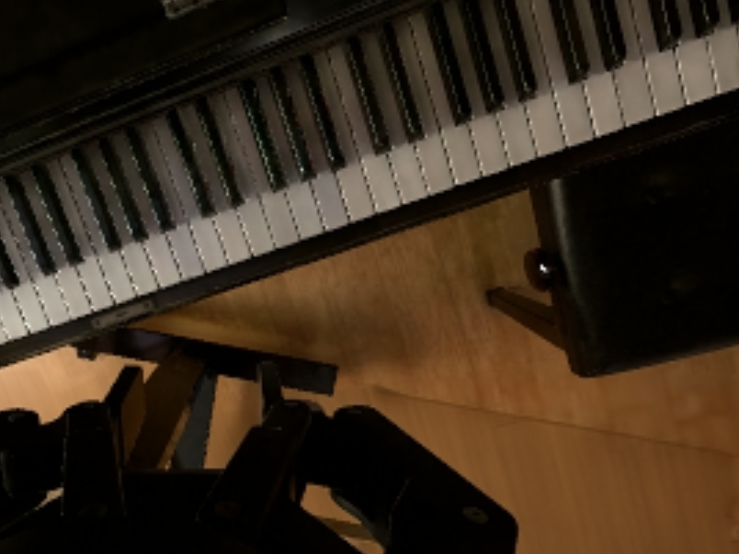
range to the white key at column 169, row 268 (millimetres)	467
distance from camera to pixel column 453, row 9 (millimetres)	481
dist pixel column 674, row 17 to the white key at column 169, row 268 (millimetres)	457
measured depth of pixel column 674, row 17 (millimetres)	496
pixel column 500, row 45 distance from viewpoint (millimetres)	490
